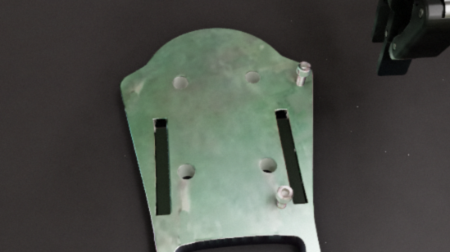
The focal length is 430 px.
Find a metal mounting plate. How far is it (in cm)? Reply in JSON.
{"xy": [249, 127], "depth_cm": 38.7}
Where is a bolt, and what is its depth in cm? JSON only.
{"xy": [285, 196], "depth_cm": 32.7}
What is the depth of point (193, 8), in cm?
49.4
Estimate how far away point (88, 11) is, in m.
0.491
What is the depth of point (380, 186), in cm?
38.1
